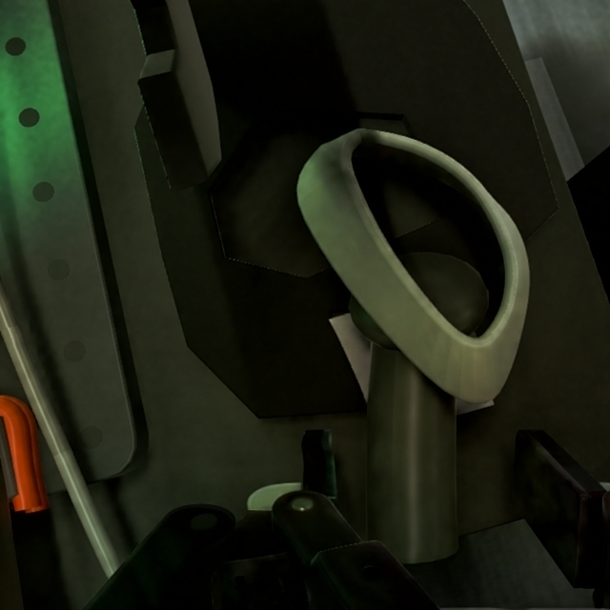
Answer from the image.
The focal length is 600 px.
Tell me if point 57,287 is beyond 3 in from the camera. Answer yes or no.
yes
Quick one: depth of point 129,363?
7.1 in
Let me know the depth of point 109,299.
7.0 in
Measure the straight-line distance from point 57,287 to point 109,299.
0.6 in
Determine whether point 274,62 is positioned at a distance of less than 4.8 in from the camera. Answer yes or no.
no
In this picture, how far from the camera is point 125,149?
7.9 in
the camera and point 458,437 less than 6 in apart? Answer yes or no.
no
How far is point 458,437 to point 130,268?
4.6 in
